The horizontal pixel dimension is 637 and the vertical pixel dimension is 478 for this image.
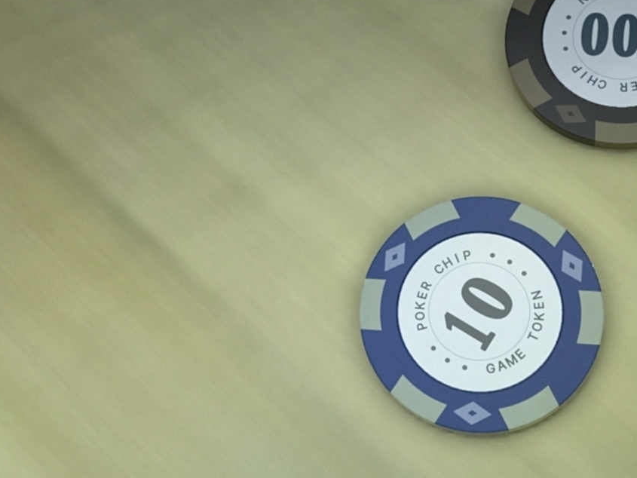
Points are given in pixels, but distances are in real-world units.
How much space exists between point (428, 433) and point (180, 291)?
0.051 meters

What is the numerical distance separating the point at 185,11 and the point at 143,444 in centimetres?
8.3

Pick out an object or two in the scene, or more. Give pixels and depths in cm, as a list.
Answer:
- blue chip [476, 325]: 18.1 cm
- black chip [599, 49]: 19.0 cm

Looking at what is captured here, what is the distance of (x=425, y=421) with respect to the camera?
181mm

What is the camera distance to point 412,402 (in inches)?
7.06

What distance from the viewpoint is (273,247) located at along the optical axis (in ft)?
0.639

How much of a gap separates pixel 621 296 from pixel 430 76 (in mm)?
52

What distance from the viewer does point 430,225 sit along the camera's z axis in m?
0.187

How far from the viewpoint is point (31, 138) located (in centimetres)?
21.0

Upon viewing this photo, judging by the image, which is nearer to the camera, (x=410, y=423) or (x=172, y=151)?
(x=410, y=423)

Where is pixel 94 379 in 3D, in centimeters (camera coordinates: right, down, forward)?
(-4.0, 2.5, 19.4)

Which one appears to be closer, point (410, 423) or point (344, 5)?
point (410, 423)

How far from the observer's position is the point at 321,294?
0.191 metres

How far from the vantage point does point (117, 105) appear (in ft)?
0.684

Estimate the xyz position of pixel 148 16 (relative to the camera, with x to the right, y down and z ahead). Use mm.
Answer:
(-33, -44, 213)

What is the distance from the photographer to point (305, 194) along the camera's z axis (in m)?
0.196

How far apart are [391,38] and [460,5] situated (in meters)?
0.014
